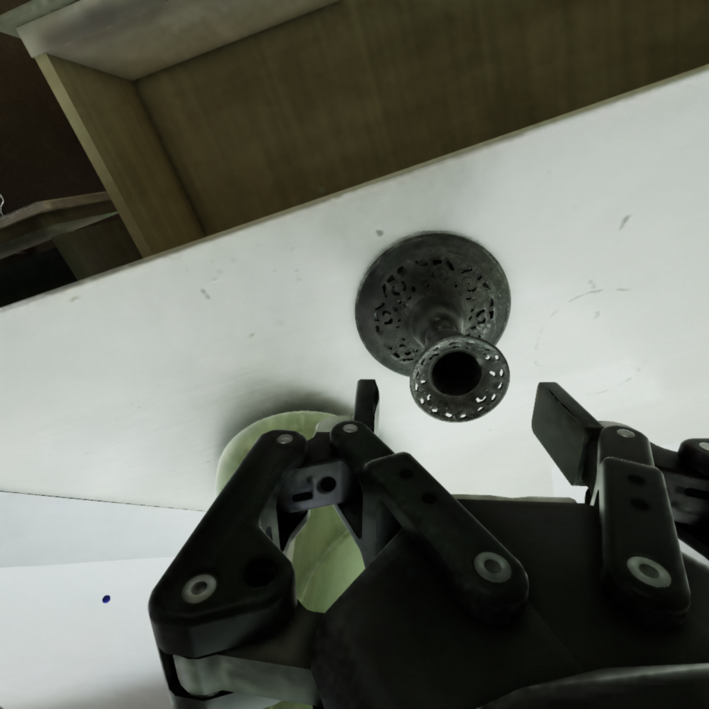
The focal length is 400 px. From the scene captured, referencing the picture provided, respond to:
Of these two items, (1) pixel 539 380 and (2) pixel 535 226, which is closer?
(2) pixel 535 226

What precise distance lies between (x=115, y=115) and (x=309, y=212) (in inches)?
10.42

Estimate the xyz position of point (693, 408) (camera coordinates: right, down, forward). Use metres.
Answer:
(0.232, 0.037, 0.276)

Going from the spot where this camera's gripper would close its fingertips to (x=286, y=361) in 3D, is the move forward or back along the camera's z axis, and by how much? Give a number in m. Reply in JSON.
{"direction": "forward", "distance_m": 0.103}

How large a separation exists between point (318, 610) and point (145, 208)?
354 millimetres

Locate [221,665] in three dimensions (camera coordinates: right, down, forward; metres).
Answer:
(-0.022, 0.052, 0.068)

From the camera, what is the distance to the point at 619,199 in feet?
0.723

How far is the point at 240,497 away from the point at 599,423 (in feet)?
0.353

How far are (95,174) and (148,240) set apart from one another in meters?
0.894

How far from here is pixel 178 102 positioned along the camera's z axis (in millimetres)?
412

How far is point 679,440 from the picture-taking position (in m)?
0.288

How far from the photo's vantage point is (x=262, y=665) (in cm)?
6.6

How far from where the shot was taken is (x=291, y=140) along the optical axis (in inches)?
16.68

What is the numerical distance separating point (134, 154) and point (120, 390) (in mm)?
231

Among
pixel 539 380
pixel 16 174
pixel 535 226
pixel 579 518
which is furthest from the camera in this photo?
pixel 16 174

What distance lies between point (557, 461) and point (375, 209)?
158 millimetres

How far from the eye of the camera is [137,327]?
0.864 ft

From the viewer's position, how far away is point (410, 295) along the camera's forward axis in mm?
233

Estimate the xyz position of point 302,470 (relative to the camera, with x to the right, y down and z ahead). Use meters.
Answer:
(-0.014, 0.032, 0.111)

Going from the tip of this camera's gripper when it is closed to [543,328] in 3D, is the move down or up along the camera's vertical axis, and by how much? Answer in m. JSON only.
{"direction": "up", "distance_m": 0.034}

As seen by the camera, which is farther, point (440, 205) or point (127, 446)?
point (127, 446)

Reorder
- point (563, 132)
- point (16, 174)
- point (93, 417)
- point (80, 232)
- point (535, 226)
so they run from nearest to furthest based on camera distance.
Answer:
point (563, 132), point (535, 226), point (93, 417), point (80, 232), point (16, 174)

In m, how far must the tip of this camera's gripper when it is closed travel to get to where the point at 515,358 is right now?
0.117

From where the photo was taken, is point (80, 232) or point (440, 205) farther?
point (80, 232)

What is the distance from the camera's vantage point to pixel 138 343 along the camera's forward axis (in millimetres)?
268

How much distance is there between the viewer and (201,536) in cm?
7.9

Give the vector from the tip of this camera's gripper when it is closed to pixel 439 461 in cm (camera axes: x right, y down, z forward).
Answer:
(2.3, 6.3, 13.5)
